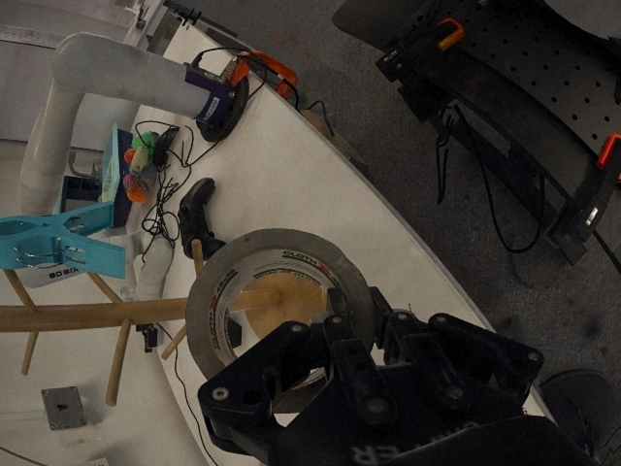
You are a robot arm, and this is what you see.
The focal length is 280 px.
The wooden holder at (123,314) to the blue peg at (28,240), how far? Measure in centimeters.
Approximately 12 cm.

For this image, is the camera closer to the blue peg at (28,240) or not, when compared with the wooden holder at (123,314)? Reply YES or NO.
YES

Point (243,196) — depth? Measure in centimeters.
Somewhere near 46 cm.

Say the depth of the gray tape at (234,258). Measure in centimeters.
About 15 cm from the camera.

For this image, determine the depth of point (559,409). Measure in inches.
Its depth is about 22 in.

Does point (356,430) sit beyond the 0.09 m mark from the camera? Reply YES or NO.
NO

